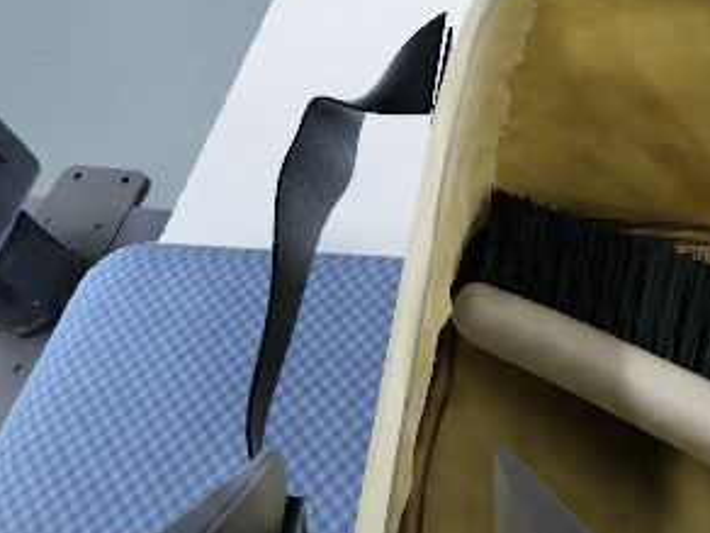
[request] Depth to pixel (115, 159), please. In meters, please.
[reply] Looks like 1.425 m.
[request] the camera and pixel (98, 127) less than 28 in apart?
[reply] No.
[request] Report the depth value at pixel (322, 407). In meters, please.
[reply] Roughly 0.256 m from the viewpoint.
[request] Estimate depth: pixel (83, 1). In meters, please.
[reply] 1.748 m.
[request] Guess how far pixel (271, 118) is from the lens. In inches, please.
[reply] Roughly 15.6 in from the viewpoint.
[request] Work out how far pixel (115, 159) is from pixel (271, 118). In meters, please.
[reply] Just about 1.138 m.
